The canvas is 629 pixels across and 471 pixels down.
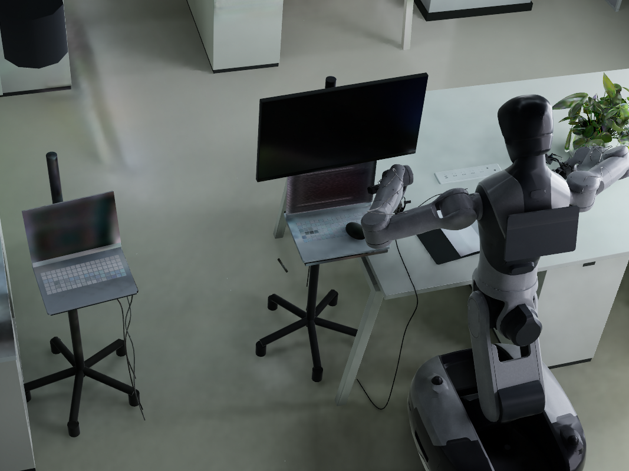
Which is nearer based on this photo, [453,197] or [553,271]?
[453,197]

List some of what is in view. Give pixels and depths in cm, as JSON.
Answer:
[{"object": "green potted plant", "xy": [589, 132], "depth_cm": 490.0}, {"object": "white power strip", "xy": [470, 173], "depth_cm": 488.4}]

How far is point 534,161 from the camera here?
3838 millimetres

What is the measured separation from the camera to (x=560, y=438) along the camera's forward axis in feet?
14.302

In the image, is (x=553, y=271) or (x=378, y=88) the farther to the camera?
(x=553, y=271)

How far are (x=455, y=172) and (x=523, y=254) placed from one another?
1.067 m

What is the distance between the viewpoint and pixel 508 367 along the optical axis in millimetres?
4245

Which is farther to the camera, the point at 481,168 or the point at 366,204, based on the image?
the point at 481,168

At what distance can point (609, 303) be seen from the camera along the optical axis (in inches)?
191.17

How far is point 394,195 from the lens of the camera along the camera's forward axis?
4.050 metres

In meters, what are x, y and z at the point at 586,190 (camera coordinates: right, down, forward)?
(0.968, -0.160, 4.000)

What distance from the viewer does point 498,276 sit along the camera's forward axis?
13.396ft

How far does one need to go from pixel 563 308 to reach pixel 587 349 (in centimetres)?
37.7

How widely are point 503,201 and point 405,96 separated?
1.821 feet

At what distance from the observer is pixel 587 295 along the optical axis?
4.769 m

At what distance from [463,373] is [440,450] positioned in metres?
0.487

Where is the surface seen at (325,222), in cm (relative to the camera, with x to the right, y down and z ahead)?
(4.4, -5.0, 441.5)

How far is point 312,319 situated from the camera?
5023 millimetres
